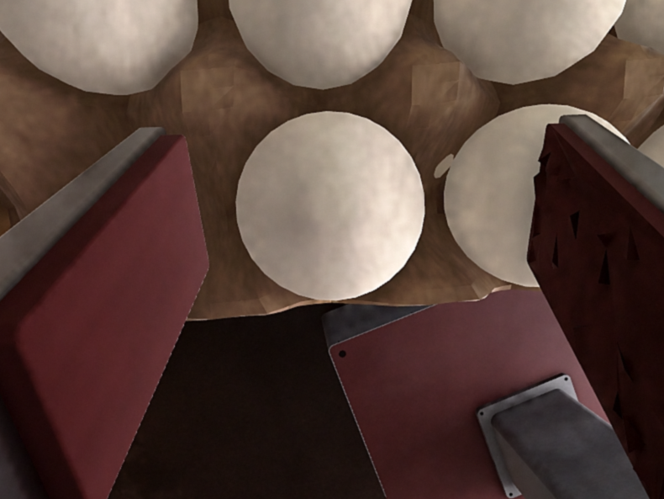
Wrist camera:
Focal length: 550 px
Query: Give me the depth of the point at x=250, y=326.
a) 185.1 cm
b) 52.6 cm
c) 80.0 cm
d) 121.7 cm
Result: d)
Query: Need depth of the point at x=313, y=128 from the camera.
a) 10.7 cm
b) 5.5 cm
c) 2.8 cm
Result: a)
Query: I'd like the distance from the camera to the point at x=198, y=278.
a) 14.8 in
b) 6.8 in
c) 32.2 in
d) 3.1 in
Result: d)
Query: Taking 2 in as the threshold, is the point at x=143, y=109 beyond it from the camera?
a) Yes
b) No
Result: a)
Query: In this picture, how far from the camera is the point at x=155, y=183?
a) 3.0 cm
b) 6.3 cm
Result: b)
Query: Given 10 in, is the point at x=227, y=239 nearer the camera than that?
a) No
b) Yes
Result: b)
